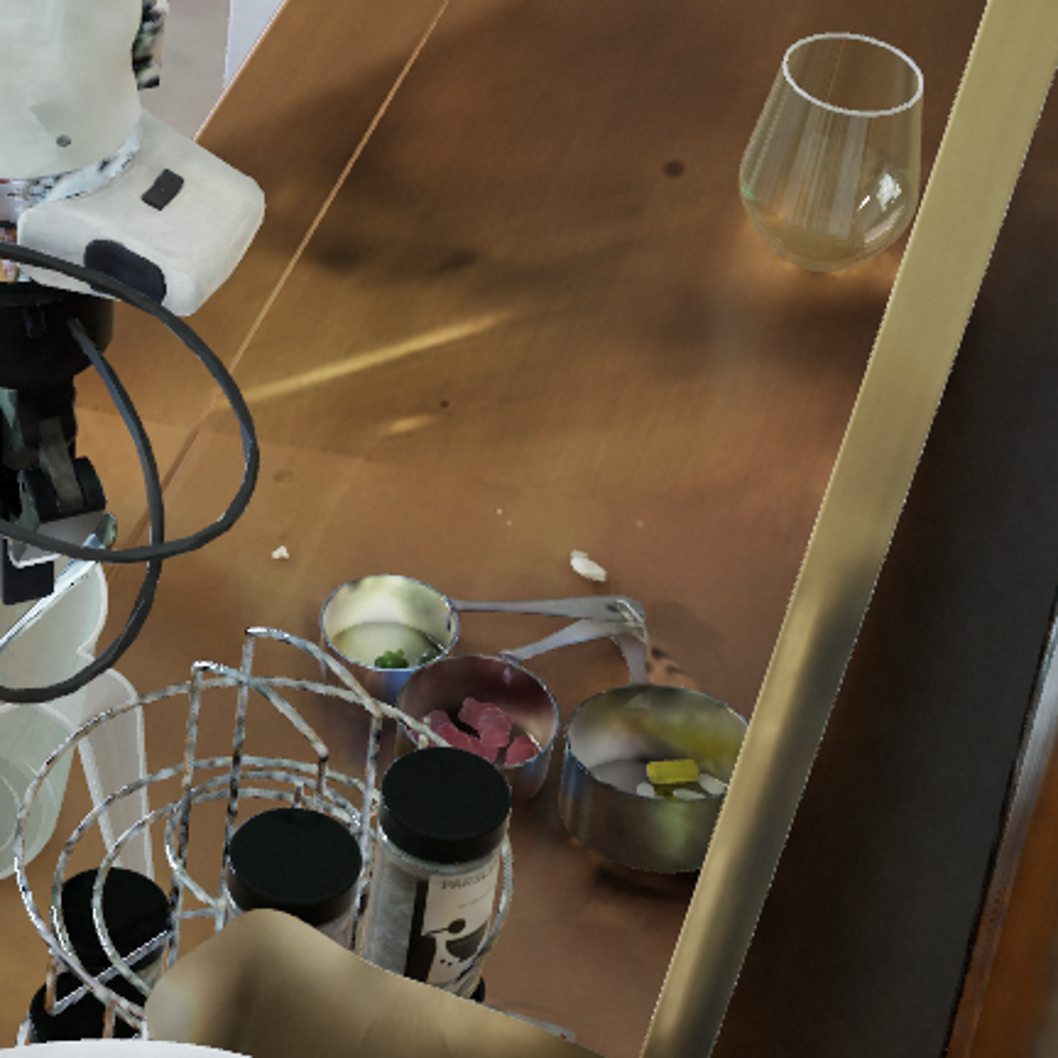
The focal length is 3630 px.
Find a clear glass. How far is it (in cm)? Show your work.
Position in the image: (826, 180)
Endpoints: (826, 271), (834, 34)
Size in pixels = √((834 − 826)² + (271 − 34)²) = 237 px
True size ≈ 12.1 cm
Distance = focal length × true size / size in pixels = 3630 × 12.1 / 237 = 185.3 cm
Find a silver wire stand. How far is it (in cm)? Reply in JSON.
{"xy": [175, 900], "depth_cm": 128.4}
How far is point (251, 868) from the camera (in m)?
1.20
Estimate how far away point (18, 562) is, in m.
1.40
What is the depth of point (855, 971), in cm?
151.2
